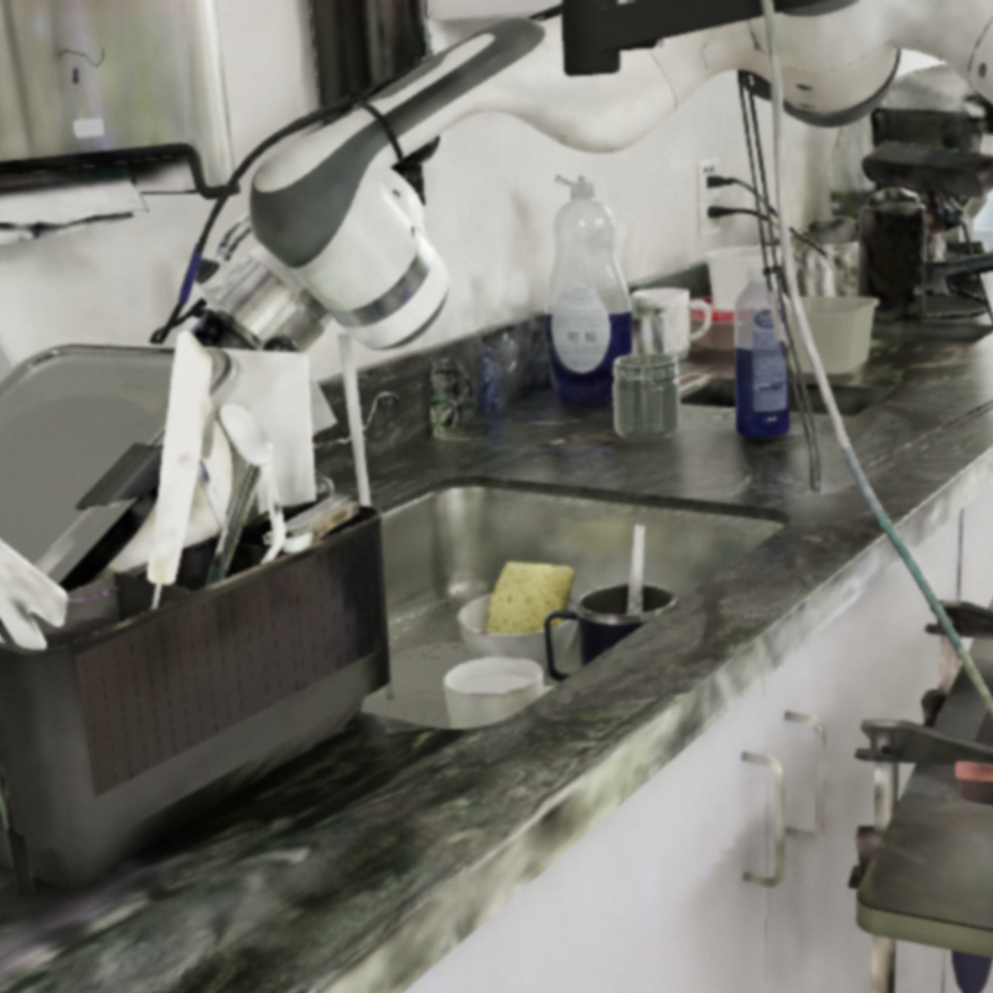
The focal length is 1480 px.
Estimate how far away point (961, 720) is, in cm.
116.6
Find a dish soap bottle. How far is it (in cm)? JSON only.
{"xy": [598, 309], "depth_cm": 178.5}
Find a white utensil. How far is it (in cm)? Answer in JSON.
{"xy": [182, 467], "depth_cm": 76.9}
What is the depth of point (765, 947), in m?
1.19
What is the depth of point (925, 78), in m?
2.36
